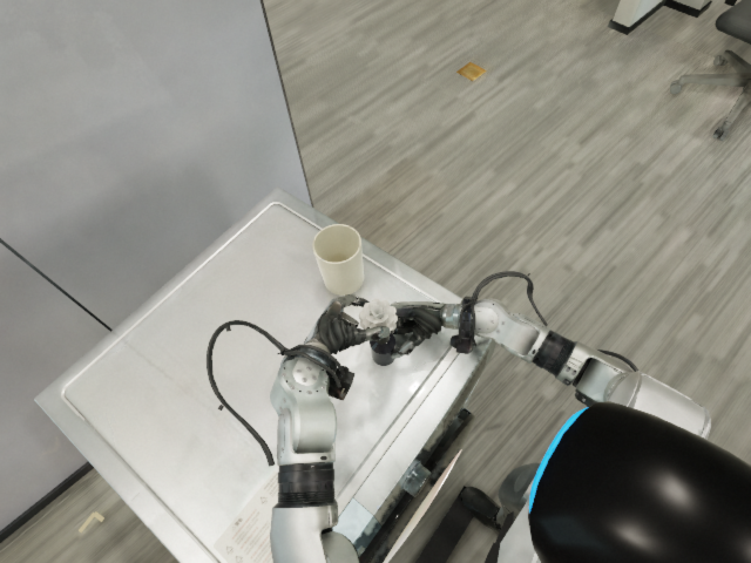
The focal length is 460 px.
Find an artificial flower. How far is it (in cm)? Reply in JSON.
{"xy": [373, 311], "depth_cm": 65.3}
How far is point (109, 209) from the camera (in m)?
1.013
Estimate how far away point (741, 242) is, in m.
1.869
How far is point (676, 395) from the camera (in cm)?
44.1
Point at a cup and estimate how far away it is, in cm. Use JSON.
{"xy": [338, 252], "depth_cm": 87.0}
